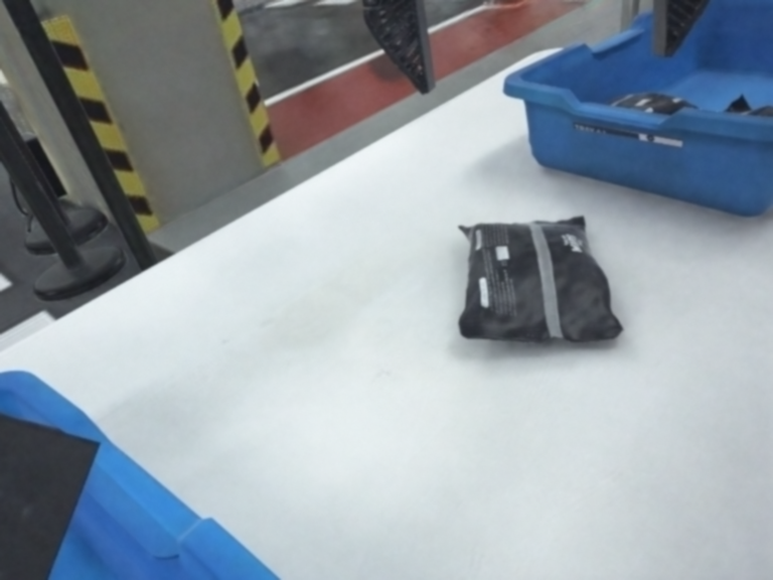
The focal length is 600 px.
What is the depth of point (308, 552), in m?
0.264
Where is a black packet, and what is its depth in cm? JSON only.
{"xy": [525, 279], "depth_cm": 35.3}
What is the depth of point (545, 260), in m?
0.361
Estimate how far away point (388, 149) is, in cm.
63.5
